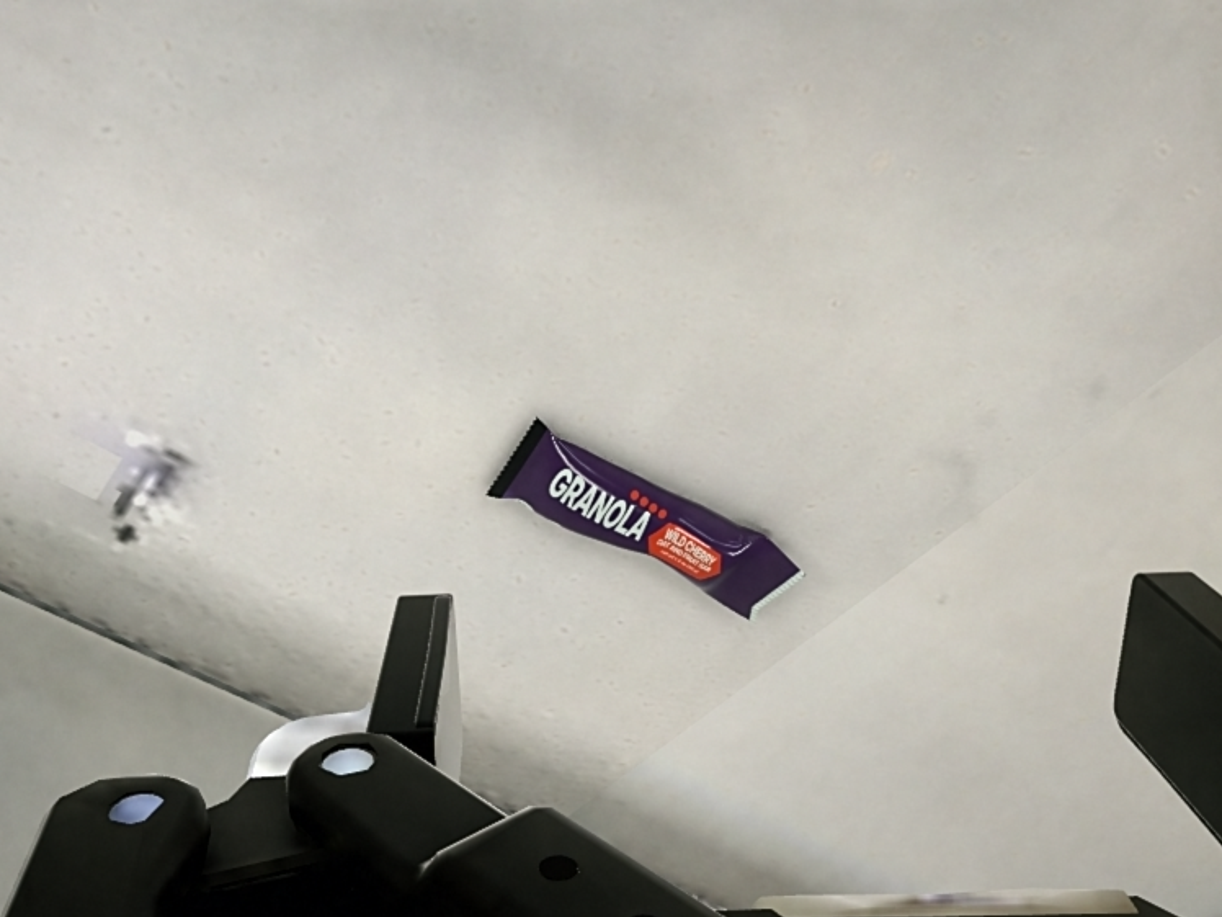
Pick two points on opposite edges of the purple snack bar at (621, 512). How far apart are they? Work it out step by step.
Physical span: about 13.5 cm
Endpoints: (511, 456), (778, 593)
Span in the image = sqrt((778 - 511)^2 + (593 - 456)^2) = 300 px
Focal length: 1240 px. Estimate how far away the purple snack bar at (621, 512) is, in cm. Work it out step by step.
Depth = focal length * physical span / span in the image = 1240 * 13.5 / 300 = 55.8 cm
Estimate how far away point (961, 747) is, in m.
0.661
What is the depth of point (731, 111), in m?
0.429
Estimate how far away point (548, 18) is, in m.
0.411
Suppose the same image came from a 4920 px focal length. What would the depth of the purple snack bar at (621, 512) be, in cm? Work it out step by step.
Depth = focal length * physical span / span in the image = 4920 * 13.5 / 300 = 221.4 cm
